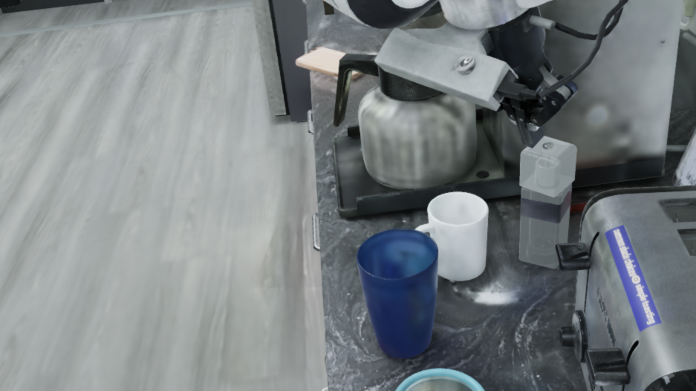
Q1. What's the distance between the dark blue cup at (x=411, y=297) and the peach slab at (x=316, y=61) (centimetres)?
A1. 83.0 cm

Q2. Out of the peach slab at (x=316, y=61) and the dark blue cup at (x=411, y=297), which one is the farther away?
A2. the peach slab

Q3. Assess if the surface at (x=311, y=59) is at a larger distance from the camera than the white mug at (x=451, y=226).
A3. yep

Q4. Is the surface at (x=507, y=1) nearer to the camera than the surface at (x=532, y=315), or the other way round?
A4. the surface at (x=507, y=1)

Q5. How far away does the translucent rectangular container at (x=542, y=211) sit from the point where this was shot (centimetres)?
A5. 90.4 cm

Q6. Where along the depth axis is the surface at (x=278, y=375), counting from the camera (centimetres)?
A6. 204.0 cm

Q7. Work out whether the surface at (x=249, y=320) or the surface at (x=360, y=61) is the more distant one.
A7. the surface at (x=249, y=320)

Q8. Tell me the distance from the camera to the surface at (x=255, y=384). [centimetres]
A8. 202.0 cm

